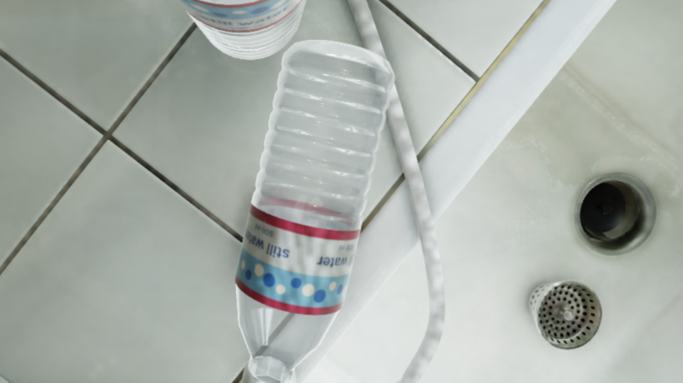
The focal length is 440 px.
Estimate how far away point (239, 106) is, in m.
0.27
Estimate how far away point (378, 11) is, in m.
0.27
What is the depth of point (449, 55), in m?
0.27
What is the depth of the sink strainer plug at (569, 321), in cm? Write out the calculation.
Actual size ≈ 8.2 cm
Edge pixels: (557, 282), (578, 347)
Size in the image = √((578 - 557)² + (347 - 282)²) = 68 px
Depth = focal length · actual size / size in the image = 440 · 8.2 / 68 = 53.1 cm
